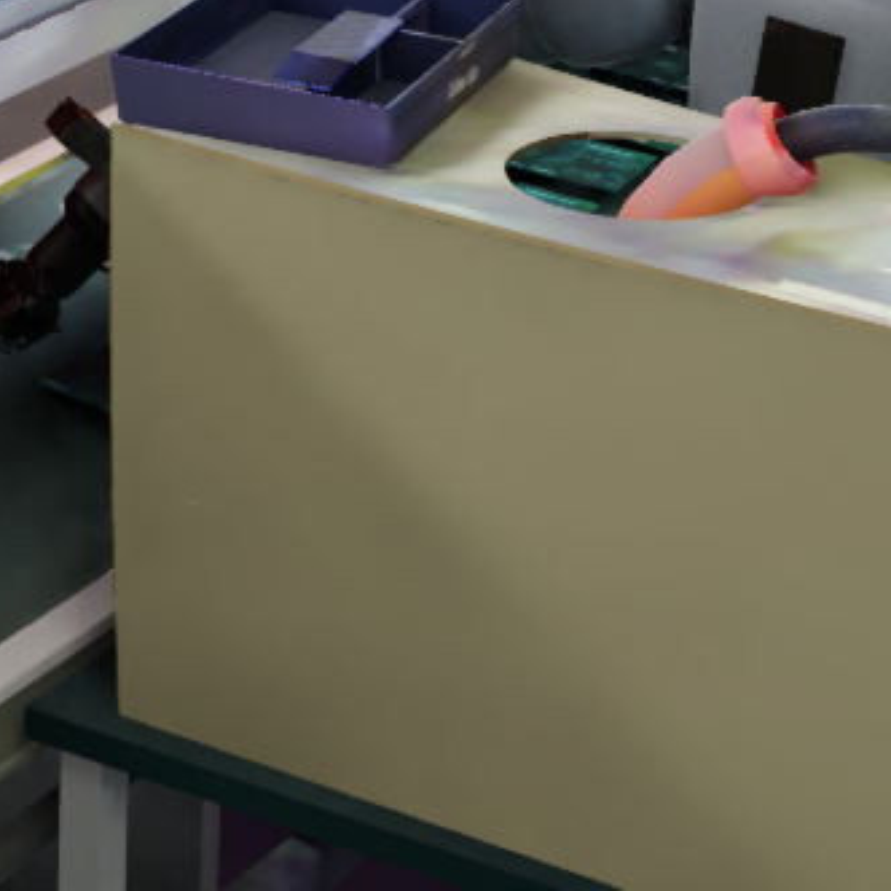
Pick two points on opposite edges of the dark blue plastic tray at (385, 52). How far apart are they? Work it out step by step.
Real size ≈ 23.6 cm
Opposite edges: (147, 27), (482, 87)
Size in the image = √((482 - 147)² + (87 - 27)²) = 340 px
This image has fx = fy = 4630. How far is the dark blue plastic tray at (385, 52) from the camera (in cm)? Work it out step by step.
Depth = focal length × real size / size in the image = 4630 × 23.6 / 340 = 321.4 cm
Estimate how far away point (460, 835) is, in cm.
314.6
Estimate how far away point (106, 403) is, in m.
3.694
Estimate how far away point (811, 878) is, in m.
2.991
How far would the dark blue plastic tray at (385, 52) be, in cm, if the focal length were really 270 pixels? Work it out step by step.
Depth = focal length × real size / size in the image = 270 × 23.6 / 340 = 18.7 cm
